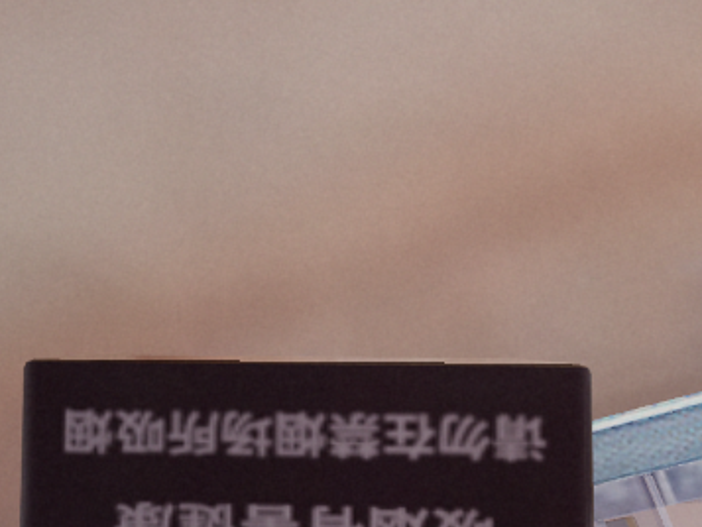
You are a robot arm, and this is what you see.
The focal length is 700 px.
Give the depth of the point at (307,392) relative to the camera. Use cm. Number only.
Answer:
6.7
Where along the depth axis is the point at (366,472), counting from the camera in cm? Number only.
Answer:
6.6
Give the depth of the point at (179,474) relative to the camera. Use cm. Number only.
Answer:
6.5
